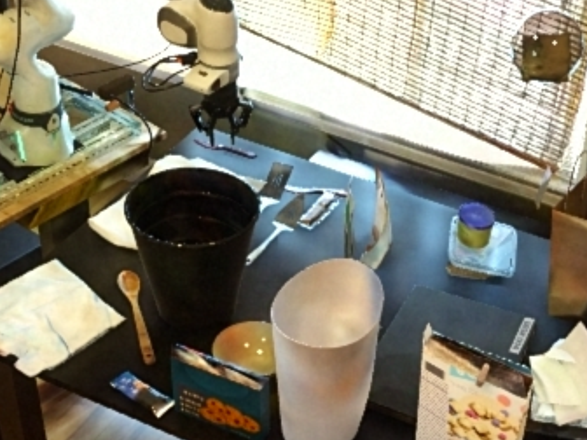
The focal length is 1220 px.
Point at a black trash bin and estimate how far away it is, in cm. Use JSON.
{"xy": [210, 231], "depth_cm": 264.1}
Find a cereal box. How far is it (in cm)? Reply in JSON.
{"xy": [451, 426], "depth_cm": 221.3}
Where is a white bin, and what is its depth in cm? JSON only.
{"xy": [313, 322], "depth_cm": 233.8}
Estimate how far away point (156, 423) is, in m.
2.381
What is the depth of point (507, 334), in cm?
258.7
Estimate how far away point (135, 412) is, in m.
2.394
